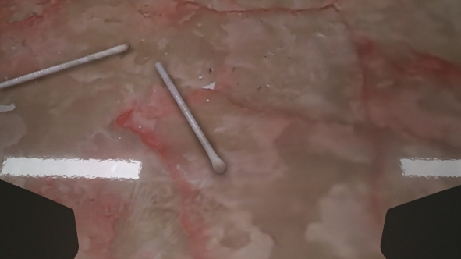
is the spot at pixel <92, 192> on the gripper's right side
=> no
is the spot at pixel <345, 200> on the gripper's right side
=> yes
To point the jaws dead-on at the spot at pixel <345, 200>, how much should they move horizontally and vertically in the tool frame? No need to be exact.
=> In the tool frame, pointing the fingers straight at the spot at pixel <345, 200> calls for a shift of 0.12 metres to the right and 0.11 metres down.
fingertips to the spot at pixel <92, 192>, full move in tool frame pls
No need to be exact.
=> Go 0.12 metres to the left, 0.11 metres down and 0.20 metres forward.
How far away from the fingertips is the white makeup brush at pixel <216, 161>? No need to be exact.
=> 0.24 metres from the fingertips.
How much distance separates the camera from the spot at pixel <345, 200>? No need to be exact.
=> Roughly 0.30 metres from the viewpoint.
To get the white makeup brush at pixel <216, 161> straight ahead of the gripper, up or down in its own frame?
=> The gripper should go down.
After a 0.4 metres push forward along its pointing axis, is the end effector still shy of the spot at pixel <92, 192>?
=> no
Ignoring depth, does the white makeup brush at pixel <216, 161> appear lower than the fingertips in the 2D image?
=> No.
